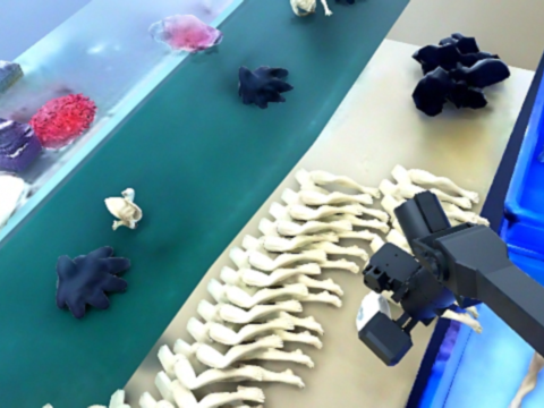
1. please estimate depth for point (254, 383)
Roughly 90.2 cm.
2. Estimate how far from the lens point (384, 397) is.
Roughly 87.0 cm.
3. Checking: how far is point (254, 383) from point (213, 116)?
Roughly 68.0 cm.
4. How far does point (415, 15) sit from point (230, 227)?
Roughly 76.4 cm.
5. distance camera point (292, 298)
Roughly 97.8 cm.
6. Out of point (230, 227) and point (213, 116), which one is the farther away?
Point (213, 116).
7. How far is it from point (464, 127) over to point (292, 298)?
Roughly 53.5 cm.
